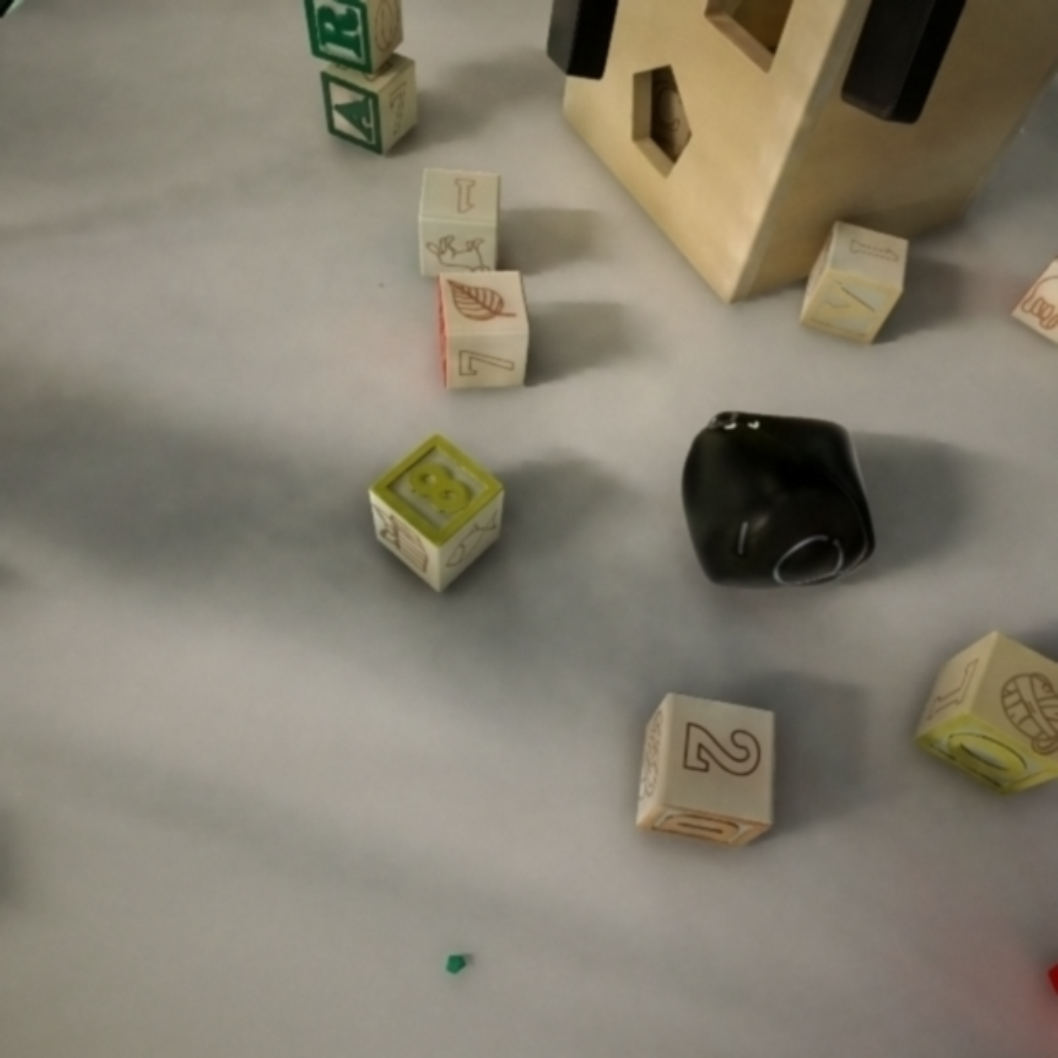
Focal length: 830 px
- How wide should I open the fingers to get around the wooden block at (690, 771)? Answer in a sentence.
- The width across the wooden block at (690, 771) works out to 3.7 cm.
